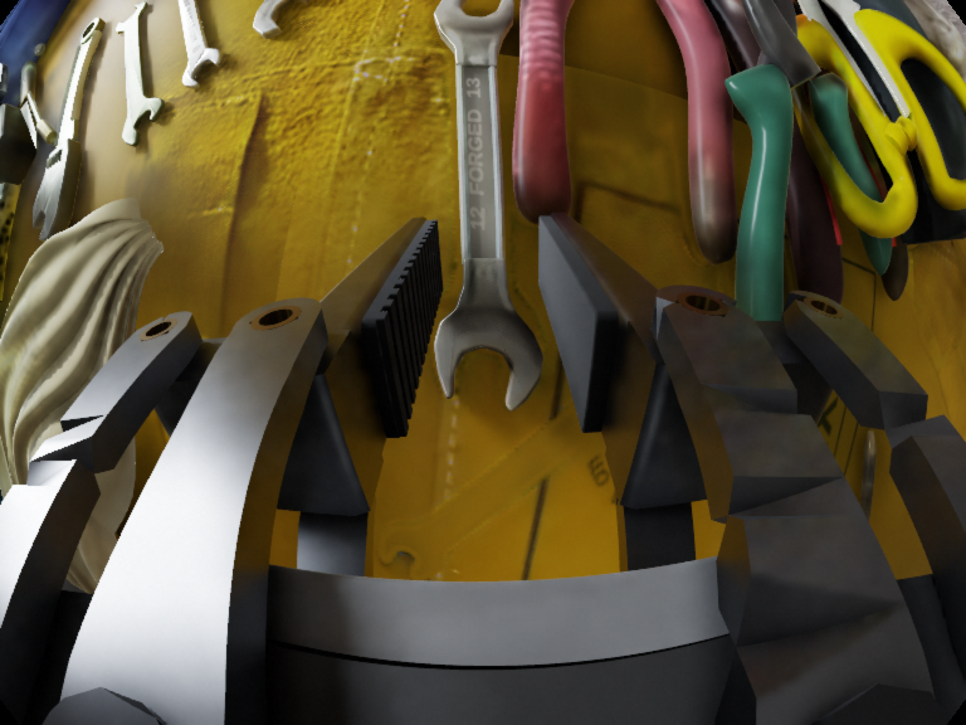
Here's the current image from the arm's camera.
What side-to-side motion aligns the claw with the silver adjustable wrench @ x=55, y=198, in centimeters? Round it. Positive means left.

21

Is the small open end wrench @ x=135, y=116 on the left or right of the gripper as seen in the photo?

left

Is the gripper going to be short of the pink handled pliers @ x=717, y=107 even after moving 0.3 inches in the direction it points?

Yes.

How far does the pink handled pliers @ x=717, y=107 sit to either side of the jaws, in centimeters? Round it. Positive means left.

-7

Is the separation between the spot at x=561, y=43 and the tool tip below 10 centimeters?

Yes.

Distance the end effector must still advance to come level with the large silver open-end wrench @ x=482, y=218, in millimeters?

8

